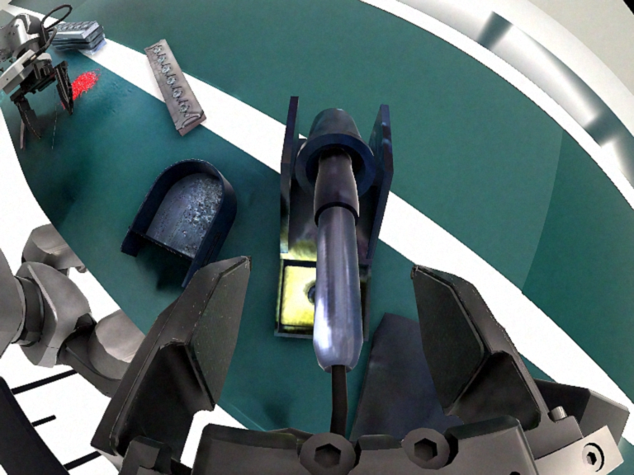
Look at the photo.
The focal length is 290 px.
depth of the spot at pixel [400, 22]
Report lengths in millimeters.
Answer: 355
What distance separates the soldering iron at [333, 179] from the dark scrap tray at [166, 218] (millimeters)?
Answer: 193
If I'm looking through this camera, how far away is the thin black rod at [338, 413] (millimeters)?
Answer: 66
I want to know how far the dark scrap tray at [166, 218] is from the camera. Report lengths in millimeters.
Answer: 253
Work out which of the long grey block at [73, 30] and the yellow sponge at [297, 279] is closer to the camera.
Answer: yellow sponge
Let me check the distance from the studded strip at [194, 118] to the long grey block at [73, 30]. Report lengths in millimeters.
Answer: 384
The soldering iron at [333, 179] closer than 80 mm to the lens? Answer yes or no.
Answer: no
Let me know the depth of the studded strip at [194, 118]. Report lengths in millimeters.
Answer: 274
